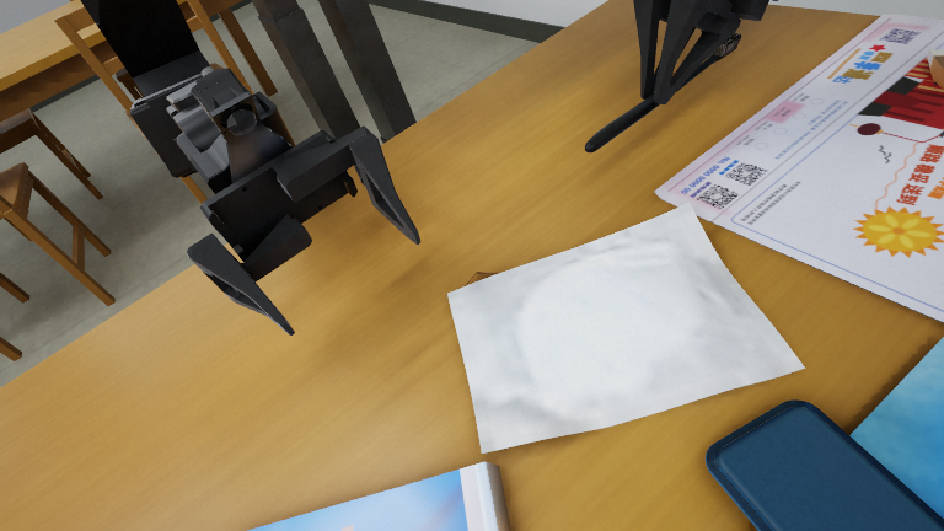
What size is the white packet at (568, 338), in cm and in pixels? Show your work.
Actual size ≈ 18.7 cm
Endpoints: (465, 369), (741, 287)
Size in the image = sqrt((741 - 465)^2 + (369 - 287)^2) = 288 px
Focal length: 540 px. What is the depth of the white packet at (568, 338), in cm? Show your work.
Distance from the camera = focal length * actual size / size in the image = 540 * 18.7 / 288 = 35.1 cm
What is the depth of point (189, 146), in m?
0.400
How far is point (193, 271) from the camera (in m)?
0.561
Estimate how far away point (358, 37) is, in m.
0.817
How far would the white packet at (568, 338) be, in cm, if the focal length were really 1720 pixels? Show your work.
Distance from the camera = focal length * actual size / size in the image = 1720 * 18.7 / 288 = 111.7 cm
